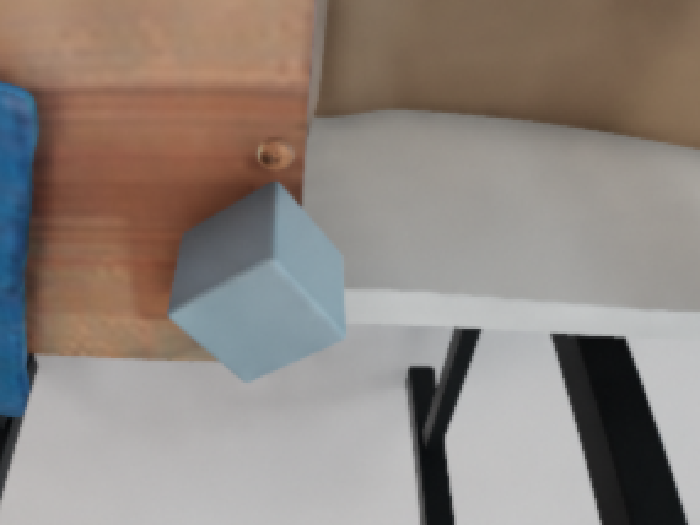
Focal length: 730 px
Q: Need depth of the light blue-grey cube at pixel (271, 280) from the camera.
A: 12.3 cm
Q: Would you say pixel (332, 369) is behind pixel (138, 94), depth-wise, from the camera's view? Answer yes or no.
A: yes
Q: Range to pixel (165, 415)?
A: 104.8 cm
